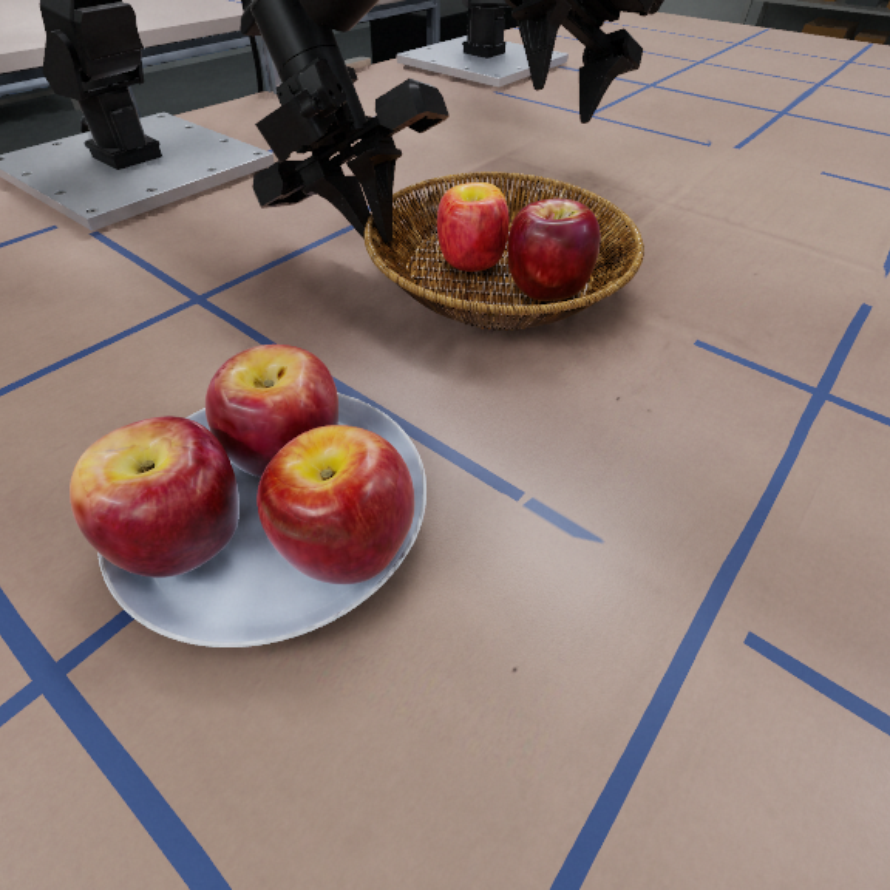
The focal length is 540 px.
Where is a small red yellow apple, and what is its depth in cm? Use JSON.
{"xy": [484, 241], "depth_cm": 47.8}
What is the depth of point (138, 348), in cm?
44.7
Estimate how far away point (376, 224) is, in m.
0.49
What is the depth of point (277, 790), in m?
0.24
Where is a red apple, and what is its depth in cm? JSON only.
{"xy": [365, 516], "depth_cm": 25.2}
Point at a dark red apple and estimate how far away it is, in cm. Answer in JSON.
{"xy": [564, 249], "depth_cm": 43.2}
